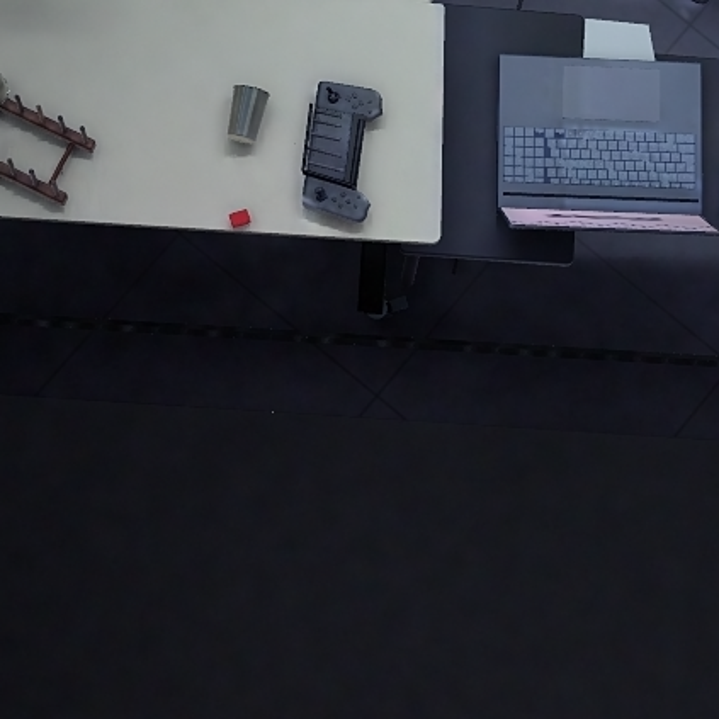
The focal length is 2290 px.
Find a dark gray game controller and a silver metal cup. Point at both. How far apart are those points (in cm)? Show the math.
Dark gray game controller: pixel (334, 143), depth ≈ 372.7 cm
Silver metal cup: pixel (245, 99), depth ≈ 369.8 cm
Offset in the image plane ≈ 15.6 cm
Depth offset = 372.7 − 369.8 = 2.9 cm
Distance = √(offset in the image plane² + depth offset²) = √(15.6² + 2.9²) = 15.9 cm
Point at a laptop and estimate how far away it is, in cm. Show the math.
Position in the image: (585, 130)
Opposite edges: (498, 141), (701, 148)
Size in the image = √((701 − 498)² + (148 − 141)²) = 203 px
Physical size ≈ 35.4 cm
Depth = focal length × physical size ÷ size in the image = 2290 × 35.4 ÷ 203 = 399.3 cm
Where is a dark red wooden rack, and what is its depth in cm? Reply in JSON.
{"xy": [80, 140], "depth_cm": 368.6}
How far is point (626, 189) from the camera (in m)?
3.946
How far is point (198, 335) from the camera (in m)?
4.452
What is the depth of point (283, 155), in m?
3.745
